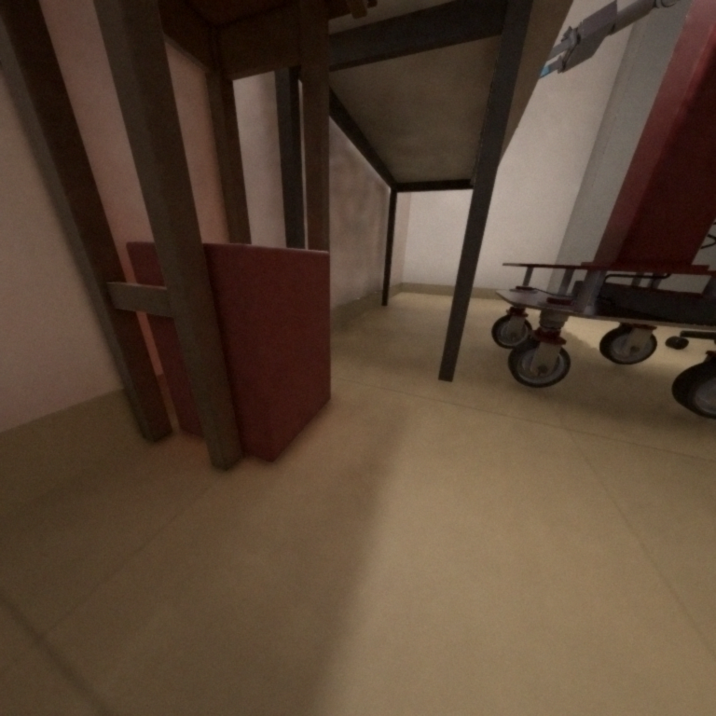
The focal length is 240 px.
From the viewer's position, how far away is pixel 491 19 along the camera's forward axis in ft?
1.454

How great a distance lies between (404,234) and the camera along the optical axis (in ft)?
7.595

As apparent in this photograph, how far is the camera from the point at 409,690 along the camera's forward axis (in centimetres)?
19.4

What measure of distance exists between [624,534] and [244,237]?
0.813 meters

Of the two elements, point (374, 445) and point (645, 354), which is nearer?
point (374, 445)

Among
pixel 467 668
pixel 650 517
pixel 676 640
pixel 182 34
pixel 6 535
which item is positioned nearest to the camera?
pixel 467 668

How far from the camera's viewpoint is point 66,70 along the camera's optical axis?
0.977 feet

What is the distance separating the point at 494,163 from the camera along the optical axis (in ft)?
1.649

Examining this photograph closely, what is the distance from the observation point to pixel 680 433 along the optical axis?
1.704ft

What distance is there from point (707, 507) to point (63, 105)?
0.996m

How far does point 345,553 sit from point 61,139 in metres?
0.581

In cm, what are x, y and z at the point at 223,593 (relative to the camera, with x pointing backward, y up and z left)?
(-24.5, -23.9, 13.7)

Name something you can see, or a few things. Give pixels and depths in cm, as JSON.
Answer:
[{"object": "dark red crate", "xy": [278, 309], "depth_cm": 34.2}]

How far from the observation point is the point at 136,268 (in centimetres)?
34.4

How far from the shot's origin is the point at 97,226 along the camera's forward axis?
316 mm

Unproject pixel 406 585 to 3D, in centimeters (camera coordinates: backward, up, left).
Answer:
(-25.6, -24.3, -5.2)

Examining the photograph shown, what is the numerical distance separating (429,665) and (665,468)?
1.744 feet

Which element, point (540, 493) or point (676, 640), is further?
point (540, 493)
